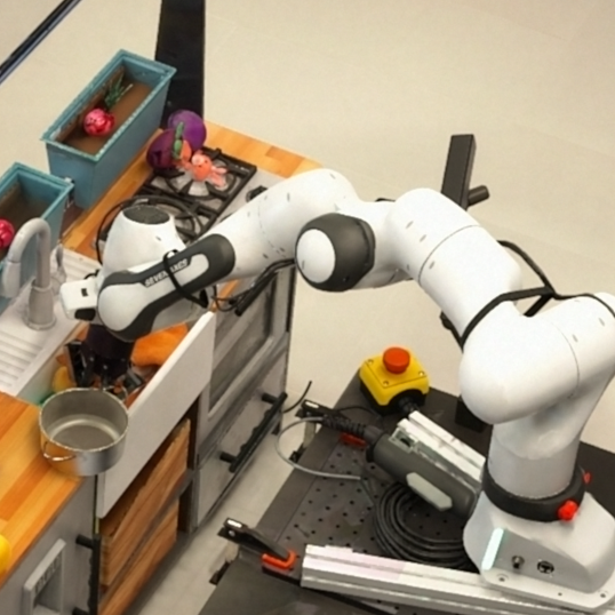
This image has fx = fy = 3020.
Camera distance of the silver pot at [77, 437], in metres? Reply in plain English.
Close to 4.37m.
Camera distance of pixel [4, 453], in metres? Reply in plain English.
Close to 4.33m.
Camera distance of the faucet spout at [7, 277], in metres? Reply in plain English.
Close to 4.37m.
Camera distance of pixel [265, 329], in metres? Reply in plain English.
Close to 4.98m.
